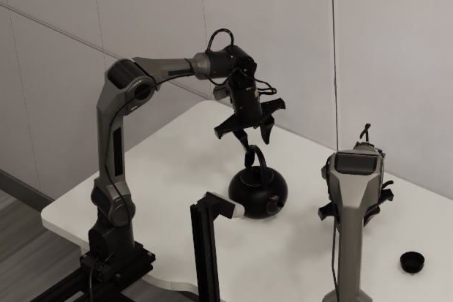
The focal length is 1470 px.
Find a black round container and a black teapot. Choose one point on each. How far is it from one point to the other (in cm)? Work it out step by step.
Black round container: pixel (407, 262), depth ≈ 312.1 cm
Black teapot: pixel (260, 197), depth ≈ 324.7 cm
Difference across the image ≈ 33.3 cm
Depth difference = 324.7 − 312.1 = 12.6 cm
Distance = √(difference across the image² + depth difference²) = √(33.3² + 12.6²) = 35.6 cm
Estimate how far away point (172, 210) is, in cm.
335.5
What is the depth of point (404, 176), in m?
3.381
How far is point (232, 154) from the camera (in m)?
3.513
